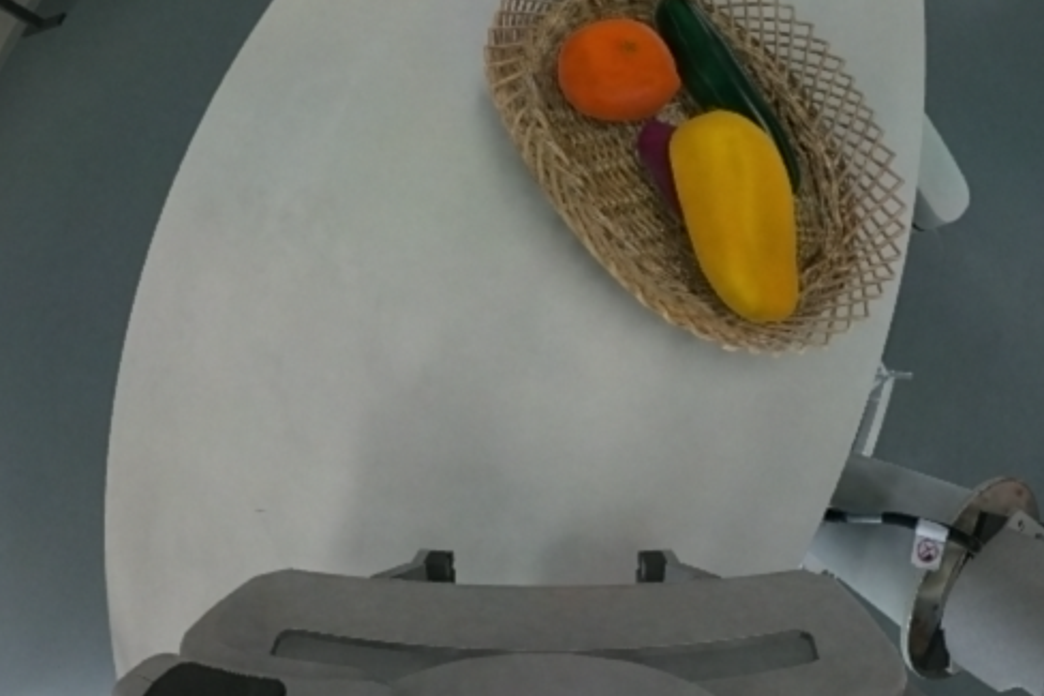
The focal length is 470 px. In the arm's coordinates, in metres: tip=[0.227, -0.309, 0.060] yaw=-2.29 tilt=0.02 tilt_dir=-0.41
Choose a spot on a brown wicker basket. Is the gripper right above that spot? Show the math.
Brown wicker basket: pixel (576, 165)
Going straight down, the gripper lands at: (547, 495)
Error right in the image ≈ 0.017 m
Error up in the image ≈ 0.211 m
Image right, in the arm's axes = (cos(yaw), sin(yaw)) = (cos(-2.29), sin(-2.29)) = (-0.659, -0.752)
Image up, in the arm's axes = (-sin(yaw), cos(yaw)) = (0.752, -0.659)
Move = error right × image right + error up × image up = 0.017 × (-0.659, -0.752) + 0.211 × (0.752, -0.659) = (0.147, -0.152) m
Target = tip + move = (0.227, -0.309) + (0.147, -0.152) = (0.374, -0.461) m
Distance to move = √(0.147² + (-0.152)²) = 0.211 m
Lined up (within 0.02 m)? 0.211 ≥ 0.02, so no
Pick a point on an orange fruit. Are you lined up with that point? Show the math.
Orange fruit: pixel (595, 76)
Going straight down, the gripper lands at: (547, 495)
Error right in the image ≈ 0.027 m
Error up in the image ≈ 0.259 m
Image right, in the arm's axes = (cos(yaw), sin(yaw)) = (cos(-2.29), sin(-2.29)) = (-0.659, -0.752)
Image up, in the arm's axes = (-sin(yaw), cos(yaw)) = (0.752, -0.659)
Move = error right × image right + error up × image up = 0.027 × (-0.659, -0.752) + 0.259 × (0.752, -0.659) = (0.177, -0.191) m
Target = tip + move = (0.227, -0.309) + (0.177, -0.191) = (0.404, -0.500) m
Distance to move = √(0.177² + (-0.191)²) = 0.260 m
Lined up (within 0.02 m)? 0.260 ≥ 0.02, so no
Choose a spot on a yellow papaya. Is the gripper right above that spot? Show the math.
Yellow papaya: pixel (745, 236)
Going straight down, the gripper lands at: (547, 495)
Error right in the image ≈ 0.103 m
Error up in the image ≈ 0.154 m
Image right, in the arm's axes = (cos(yaw), sin(yaw)) = (cos(-2.29), sin(-2.29)) = (-0.659, -0.752)
Image up, in the arm's axes = (-sin(yaw), cos(yaw)) = (0.752, -0.659)
Move = error right × image right + error up × image up = 0.103 × (-0.659, -0.752) + 0.154 × (0.752, -0.659) = (0.048, -0.179) m
Target = tip + move = (0.227, -0.309) + (0.048, -0.179) = (0.275, -0.488) m
Distance to move = √(0.048² + (-0.179)²) = 0.185 m
Lined up (within 0.02 m)? 0.185 ≥ 0.02, so no
